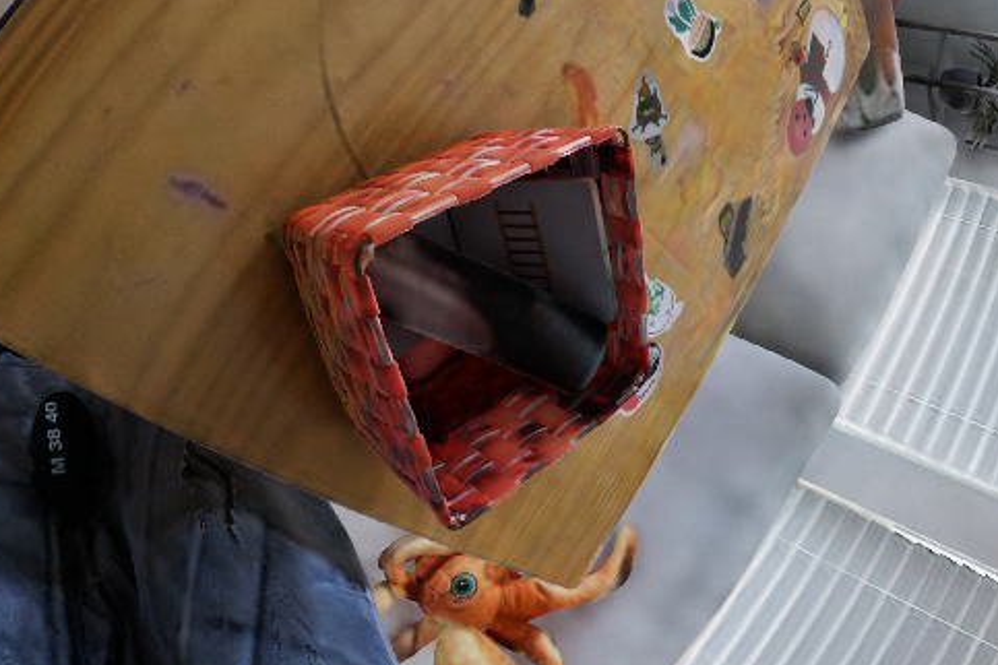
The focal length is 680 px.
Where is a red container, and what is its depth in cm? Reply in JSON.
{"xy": [447, 387], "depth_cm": 33.5}
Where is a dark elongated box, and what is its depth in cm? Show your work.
Position in the image: (548, 329)
Edges: (467, 350), (501, 272)
Span in pixels = √((501 − 467)² + (350 − 272)²) = 85 px
Physical span ≈ 3.7 cm
Depth = focal length × physical span / span in pixels = 680 × 3.7 / 85 = 29.6 cm
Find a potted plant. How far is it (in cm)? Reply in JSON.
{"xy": [994, 118], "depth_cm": 144.8}
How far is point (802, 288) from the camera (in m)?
1.400
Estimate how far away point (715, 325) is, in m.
0.528
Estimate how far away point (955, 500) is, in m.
1.227
